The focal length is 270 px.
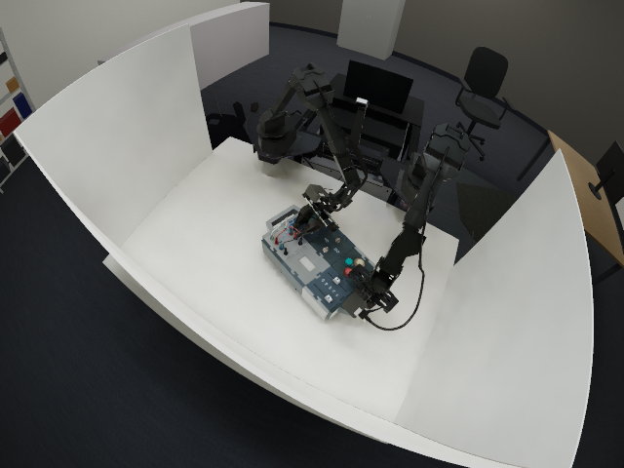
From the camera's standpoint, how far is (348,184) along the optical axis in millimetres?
755

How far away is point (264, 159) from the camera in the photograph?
1.013 meters

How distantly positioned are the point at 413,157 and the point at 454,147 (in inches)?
19.11

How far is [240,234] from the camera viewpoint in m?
0.928

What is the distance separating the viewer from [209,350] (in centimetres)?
70.8

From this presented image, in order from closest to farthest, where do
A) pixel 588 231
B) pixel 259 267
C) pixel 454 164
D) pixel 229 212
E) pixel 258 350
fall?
pixel 454 164, pixel 258 350, pixel 259 267, pixel 229 212, pixel 588 231

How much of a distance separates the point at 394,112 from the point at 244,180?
0.827 m

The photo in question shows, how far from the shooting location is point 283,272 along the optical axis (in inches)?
32.61

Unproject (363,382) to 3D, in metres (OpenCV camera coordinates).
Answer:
(0.149, 0.434, 0.697)

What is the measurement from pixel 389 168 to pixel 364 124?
378 millimetres

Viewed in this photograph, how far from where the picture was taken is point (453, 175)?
1.808 ft

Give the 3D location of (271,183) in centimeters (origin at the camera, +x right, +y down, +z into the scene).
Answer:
(-16.3, -20.2, 106.5)

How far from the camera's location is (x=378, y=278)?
60.9 centimetres

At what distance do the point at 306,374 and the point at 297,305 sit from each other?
0.705 ft

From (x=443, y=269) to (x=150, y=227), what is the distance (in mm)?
1117

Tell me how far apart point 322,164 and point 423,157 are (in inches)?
28.23

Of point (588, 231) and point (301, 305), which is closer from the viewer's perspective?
point (301, 305)

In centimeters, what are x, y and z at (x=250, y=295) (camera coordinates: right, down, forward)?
(-19.3, 19.3, 81.4)

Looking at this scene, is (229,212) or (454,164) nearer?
(454,164)

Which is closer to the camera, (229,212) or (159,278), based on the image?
(159,278)

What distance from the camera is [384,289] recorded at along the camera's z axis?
1.985 ft

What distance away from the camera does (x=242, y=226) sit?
3.104 feet

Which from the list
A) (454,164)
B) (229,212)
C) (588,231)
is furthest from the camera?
(588,231)
